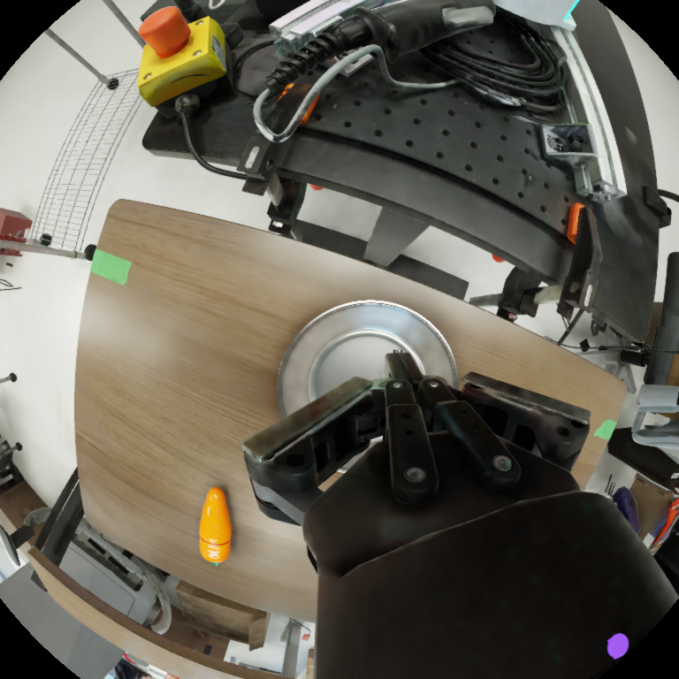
Question: What is the distance between the surface at (500, 506) and the orange toy carrot at (208, 548), measured point to point? In millimeters, please.
Answer: 288 mm.

Question: Distance of the orange toy carrot at (208, 548) from the lens? In millimeters, please.
Answer: 220 mm.

Question: Calculate the distance from the surface at (36, 255) to the stop button at (173, 73). In millimeters, please.
Answer: 1630 mm.

Question: What's the range from the camera to the surface at (523, 591)? In millimeters, please.
Answer: 21 mm.

Question: If I'm looking through this camera, how far away is the surface at (310, 329)? In millimeters, please.
Answer: 208 mm.

Question: So how far away from us is the stop button at (173, 73) in this picture? In millimeters, please.
Answer: 143 mm.

Question: Where along the depth axis is the surface at (36, 255), counting from the camera? In millimeters, please.
Answer: 893 mm.

